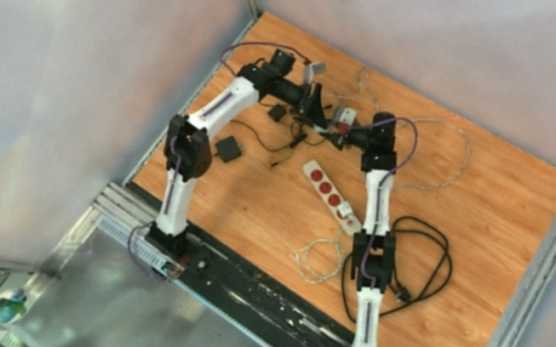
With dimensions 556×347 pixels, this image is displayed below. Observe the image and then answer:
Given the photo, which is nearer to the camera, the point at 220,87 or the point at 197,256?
the point at 197,256

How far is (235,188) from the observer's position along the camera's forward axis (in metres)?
1.387

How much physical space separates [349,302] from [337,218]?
23.2 cm

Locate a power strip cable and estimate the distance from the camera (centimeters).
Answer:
(409,304), 119.5 centimeters

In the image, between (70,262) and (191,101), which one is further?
(191,101)

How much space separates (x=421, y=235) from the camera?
125.2 cm

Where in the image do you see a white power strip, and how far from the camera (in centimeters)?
(322, 185), 131.1 centimeters

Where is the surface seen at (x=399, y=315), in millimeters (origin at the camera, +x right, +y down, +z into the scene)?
(327, 383, 1197)

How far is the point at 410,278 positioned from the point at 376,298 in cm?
28.5

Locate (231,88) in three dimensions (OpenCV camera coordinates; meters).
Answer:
(-0.106, -0.199, 1.089)

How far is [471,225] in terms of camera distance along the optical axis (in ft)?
4.053

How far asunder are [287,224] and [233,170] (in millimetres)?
238

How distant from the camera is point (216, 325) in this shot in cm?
127.0

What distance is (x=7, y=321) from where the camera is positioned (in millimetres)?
1312

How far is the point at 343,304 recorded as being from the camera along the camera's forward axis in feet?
4.043

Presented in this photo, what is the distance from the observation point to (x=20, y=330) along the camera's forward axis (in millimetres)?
1358

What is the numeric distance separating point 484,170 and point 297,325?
691 millimetres

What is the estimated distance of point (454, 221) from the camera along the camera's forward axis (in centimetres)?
124.7

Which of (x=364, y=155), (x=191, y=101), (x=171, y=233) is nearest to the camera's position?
(x=364, y=155)
